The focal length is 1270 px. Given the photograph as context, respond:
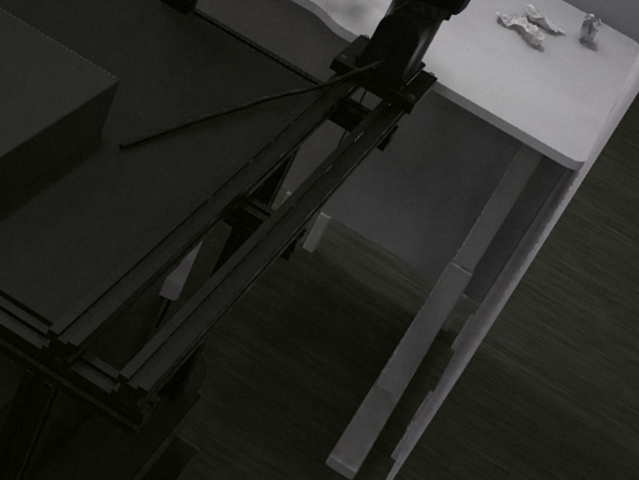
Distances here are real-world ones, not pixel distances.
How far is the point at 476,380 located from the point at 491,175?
42.6cm

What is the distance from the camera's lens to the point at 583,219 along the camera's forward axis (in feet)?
10.997

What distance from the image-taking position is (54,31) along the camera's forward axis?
1515 millimetres

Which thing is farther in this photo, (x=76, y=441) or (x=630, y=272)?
(x=630, y=272)

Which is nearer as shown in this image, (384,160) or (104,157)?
(104,157)

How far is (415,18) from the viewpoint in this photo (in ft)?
5.333

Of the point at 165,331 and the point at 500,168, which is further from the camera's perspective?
the point at 500,168

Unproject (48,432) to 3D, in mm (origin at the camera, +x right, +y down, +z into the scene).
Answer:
(-334, 238, 1557)

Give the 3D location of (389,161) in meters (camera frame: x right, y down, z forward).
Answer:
(0.142, -0.160, 2.568)

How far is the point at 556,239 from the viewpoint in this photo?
3208 mm

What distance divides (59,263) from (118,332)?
1.409ft

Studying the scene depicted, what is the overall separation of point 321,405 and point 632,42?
0.864 meters

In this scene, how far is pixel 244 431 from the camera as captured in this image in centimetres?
220.7

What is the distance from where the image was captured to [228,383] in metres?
2.287

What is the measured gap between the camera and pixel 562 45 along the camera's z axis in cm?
213.0

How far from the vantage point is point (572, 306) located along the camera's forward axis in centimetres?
298.3

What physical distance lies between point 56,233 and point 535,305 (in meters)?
1.868
